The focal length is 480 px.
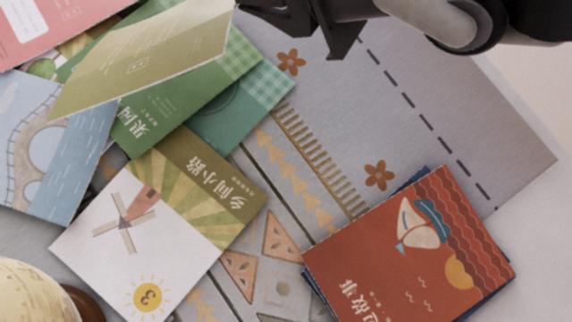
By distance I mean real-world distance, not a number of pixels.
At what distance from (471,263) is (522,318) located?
100 millimetres

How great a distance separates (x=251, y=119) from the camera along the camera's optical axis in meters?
0.646

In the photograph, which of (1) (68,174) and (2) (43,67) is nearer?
(1) (68,174)

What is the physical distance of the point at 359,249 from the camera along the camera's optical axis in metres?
0.600

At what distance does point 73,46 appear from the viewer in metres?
0.643

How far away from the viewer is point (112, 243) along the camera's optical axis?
595 millimetres

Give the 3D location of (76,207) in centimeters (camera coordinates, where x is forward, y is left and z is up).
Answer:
(58.7, 25.8, -5.8)

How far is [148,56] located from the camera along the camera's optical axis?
0.456 metres

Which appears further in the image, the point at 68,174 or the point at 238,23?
the point at 238,23

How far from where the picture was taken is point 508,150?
66.5 centimetres

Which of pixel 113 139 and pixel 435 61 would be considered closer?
pixel 113 139

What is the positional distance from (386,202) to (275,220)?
0.145 m

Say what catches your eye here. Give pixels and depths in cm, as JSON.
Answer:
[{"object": "teal book", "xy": [230, 110], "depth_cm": 64.6}, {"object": "windmill book", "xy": [149, 223], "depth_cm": 60.3}, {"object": "olive green book", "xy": [101, 74], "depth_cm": 48.8}, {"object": "blue book", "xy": [468, 312], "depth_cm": 59.8}, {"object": "red book", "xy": [358, 268], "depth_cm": 59.5}]

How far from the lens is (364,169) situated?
2.116ft

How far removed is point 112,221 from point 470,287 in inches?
18.08

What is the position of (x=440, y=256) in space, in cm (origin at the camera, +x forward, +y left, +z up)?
(60.6, -19.6, -12.1)

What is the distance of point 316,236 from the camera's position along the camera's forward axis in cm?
62.0

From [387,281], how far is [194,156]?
11.54 inches
